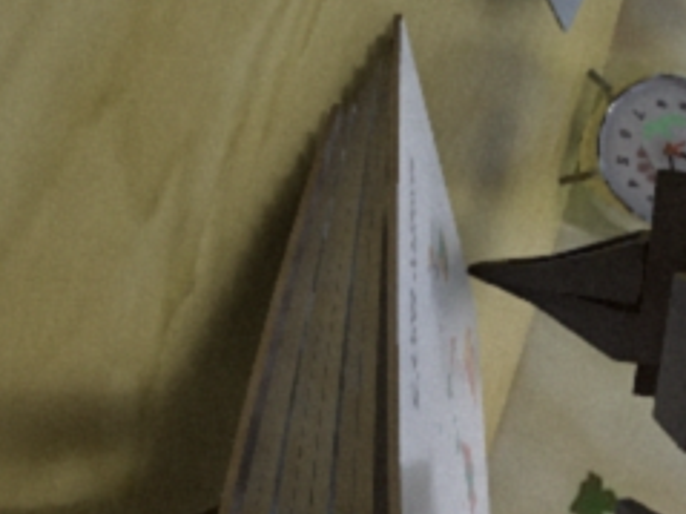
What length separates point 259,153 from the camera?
125 millimetres

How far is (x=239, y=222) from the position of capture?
126 millimetres

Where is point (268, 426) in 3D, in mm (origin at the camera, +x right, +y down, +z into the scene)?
(-14, 30, 112)

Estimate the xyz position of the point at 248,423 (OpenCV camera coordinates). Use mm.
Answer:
(-17, 29, 111)

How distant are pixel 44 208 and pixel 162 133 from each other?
0.080 feet

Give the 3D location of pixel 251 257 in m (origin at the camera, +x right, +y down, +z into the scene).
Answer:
(-0.019, 0.000, 0.133)

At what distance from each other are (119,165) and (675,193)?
178 mm

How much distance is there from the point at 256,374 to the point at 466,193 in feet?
0.496

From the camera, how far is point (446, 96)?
7.80 inches

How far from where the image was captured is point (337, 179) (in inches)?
5.30

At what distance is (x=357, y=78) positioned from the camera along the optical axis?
0.486 ft

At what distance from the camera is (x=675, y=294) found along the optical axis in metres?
0.152

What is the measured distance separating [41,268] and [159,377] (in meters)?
0.038

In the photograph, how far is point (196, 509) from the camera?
0.456 feet

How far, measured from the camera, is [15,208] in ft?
0.264

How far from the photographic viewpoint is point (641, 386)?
251 millimetres

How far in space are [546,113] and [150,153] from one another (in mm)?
272

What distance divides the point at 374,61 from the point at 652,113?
299 millimetres
